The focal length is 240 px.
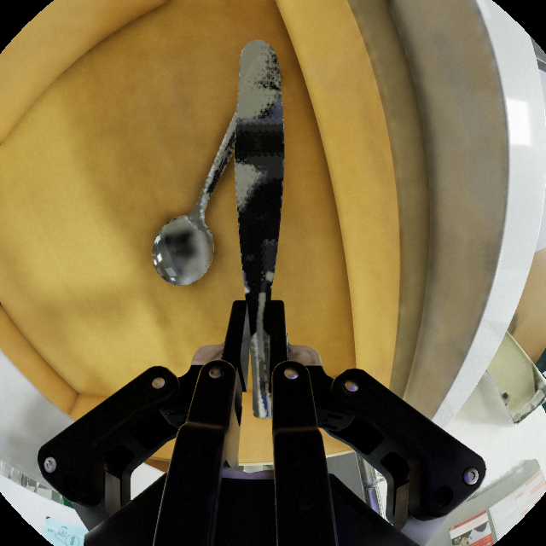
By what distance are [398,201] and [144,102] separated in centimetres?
15.5

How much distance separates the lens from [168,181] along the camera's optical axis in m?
0.141

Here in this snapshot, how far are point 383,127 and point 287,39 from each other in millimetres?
109

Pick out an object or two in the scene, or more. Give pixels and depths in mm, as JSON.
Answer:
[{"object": "spoon", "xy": [189, 237], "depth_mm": 159}, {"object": "table knife", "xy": [255, 133], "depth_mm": 72}]

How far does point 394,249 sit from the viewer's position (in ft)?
0.243

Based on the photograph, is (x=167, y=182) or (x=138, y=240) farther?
(x=138, y=240)

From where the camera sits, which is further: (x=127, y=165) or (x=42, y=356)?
(x=42, y=356)

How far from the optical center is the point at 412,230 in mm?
65

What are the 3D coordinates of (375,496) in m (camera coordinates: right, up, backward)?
(0.366, -0.797, -0.538)

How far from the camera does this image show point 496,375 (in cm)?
105.0

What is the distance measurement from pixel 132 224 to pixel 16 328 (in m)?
0.337

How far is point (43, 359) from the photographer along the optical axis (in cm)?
25.7

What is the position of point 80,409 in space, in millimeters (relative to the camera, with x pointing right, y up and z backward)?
(-333, -237, -275)

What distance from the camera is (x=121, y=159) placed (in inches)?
5.11

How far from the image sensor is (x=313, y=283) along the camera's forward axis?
184 millimetres

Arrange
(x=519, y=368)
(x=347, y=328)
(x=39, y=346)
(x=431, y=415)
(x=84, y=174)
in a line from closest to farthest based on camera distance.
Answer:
(x=431, y=415)
(x=84, y=174)
(x=347, y=328)
(x=39, y=346)
(x=519, y=368)

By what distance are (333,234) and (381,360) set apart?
3.52 inches

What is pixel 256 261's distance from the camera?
3.81 inches
